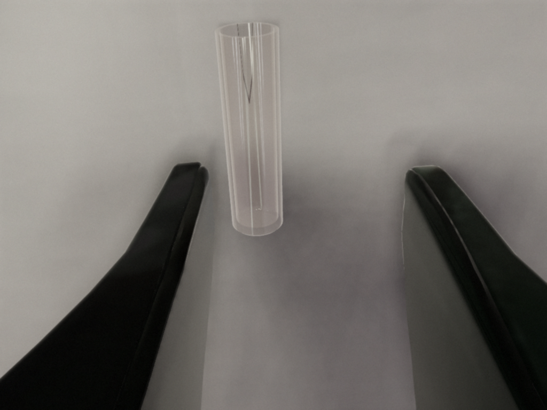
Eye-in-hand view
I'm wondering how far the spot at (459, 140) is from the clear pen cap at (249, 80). Approximately 4.4 centimetres.
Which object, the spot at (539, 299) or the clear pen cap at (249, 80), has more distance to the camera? That would be the clear pen cap at (249, 80).
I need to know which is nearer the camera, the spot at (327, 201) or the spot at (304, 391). It looks like the spot at (327, 201) is nearer.
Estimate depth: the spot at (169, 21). Maybe 9.4 centimetres.
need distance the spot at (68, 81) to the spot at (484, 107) They're about 7.2 centimetres apart.
